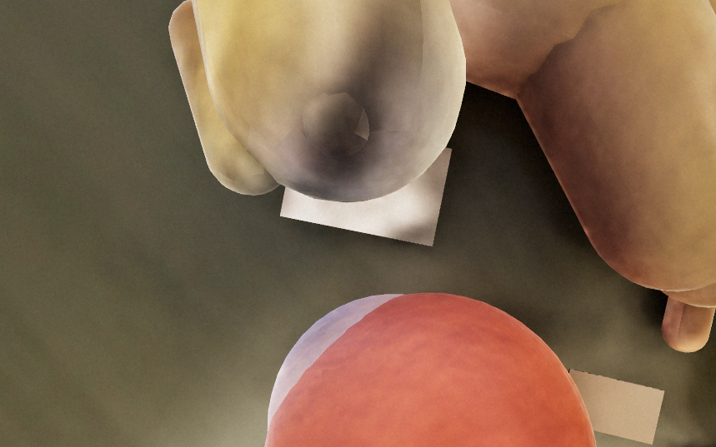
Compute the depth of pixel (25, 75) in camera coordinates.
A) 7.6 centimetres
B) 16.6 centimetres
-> B) 16.6 centimetres
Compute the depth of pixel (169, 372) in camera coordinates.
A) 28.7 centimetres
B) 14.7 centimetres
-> B) 14.7 centimetres
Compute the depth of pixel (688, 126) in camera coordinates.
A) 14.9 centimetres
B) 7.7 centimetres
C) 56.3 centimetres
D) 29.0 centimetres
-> B) 7.7 centimetres
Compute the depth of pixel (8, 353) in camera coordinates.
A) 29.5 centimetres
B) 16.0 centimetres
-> B) 16.0 centimetres
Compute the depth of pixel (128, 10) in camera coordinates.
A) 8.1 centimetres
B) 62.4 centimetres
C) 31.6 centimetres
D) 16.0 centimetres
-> D) 16.0 centimetres
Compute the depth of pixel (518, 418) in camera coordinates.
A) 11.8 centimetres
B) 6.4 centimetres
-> B) 6.4 centimetres
